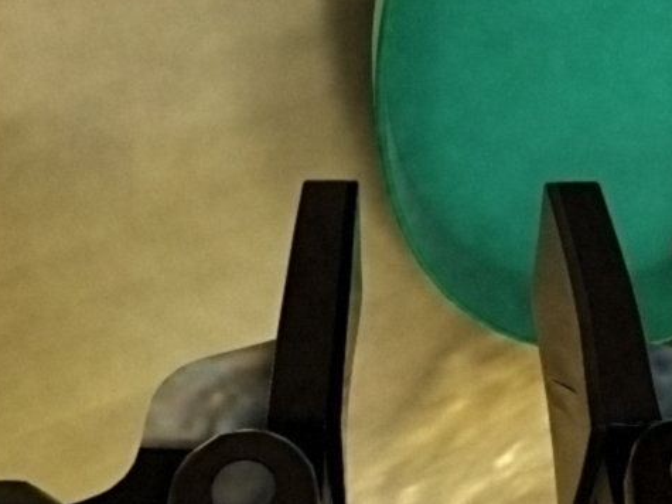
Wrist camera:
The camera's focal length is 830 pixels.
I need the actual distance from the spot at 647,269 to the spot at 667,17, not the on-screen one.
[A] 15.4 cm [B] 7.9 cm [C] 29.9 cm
[B] 7.9 cm
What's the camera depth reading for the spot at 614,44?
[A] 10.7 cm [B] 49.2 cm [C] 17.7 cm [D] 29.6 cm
[C] 17.7 cm
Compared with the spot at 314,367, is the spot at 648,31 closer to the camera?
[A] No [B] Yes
[A] No
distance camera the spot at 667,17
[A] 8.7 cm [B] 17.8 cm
[B] 17.8 cm
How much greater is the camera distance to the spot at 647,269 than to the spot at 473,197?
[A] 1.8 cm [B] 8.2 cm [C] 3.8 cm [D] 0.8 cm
[C] 3.8 cm
